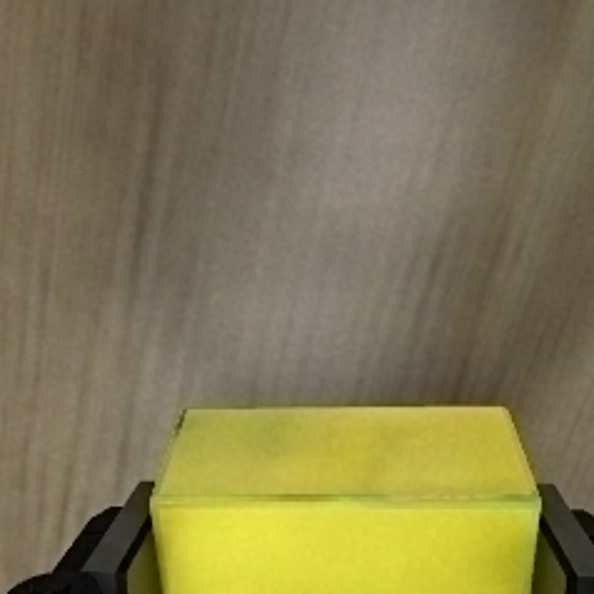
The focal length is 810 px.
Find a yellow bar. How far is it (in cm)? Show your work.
Pixel: (320, 552)
Edge pixels: (152, 521), (539, 521)
Apparent size = 539 - 152 = 387 px
Physical size ≈ 6.0 cm
Distance from the camera = focal length · physical size / apparent size = 810 · 6.0 / 387 = 12.6 cm
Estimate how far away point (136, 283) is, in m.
0.166
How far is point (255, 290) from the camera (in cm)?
16.6
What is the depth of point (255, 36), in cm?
14.6
